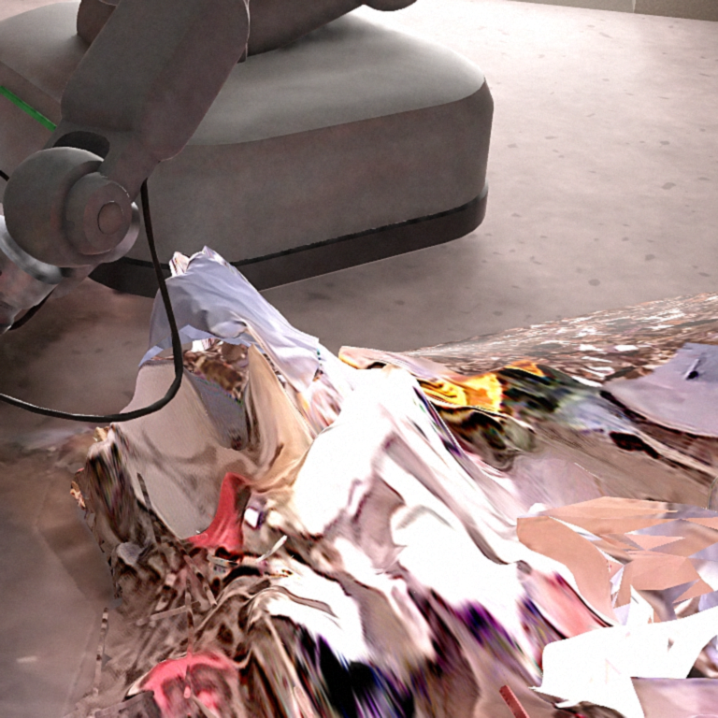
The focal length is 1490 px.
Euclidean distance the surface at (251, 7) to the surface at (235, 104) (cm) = 18
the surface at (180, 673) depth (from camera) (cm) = 122
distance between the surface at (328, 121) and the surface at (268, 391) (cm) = 52
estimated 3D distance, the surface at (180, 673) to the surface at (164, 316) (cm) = 39
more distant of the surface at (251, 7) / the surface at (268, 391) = surface at (251, 7)
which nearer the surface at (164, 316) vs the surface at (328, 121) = surface at (164, 316)
